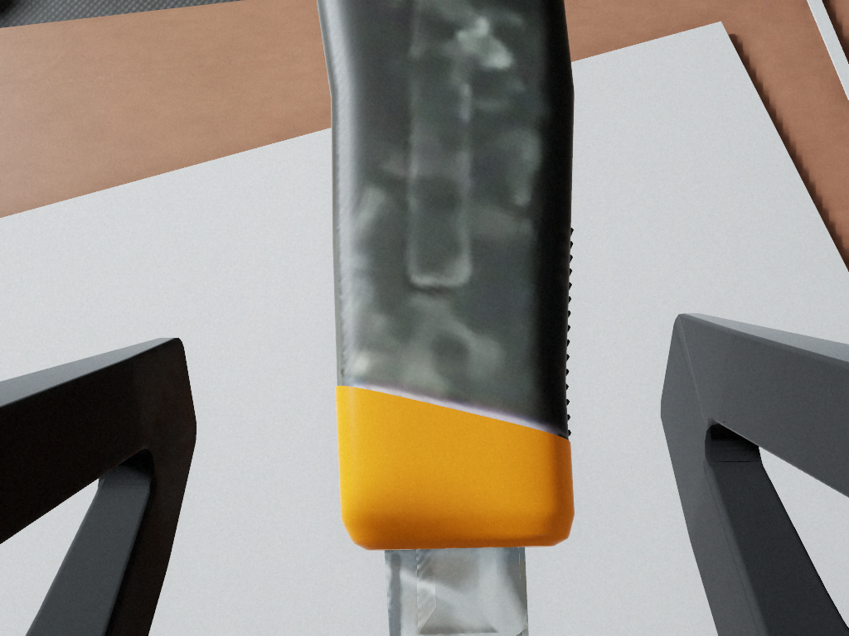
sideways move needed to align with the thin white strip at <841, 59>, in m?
right 0.126 meters
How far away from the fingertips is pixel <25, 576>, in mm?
~150 millimeters
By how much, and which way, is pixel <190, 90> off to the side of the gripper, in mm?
left 72 millimeters
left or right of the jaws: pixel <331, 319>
left
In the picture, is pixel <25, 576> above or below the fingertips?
below
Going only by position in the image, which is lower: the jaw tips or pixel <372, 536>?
pixel <372, 536>
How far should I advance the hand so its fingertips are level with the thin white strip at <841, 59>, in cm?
~16.6 centimeters
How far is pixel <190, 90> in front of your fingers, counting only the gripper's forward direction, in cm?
~16.2 centimeters
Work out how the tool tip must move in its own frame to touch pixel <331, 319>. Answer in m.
left 0.026 meters, down 0.049 meters and forward 0.107 meters
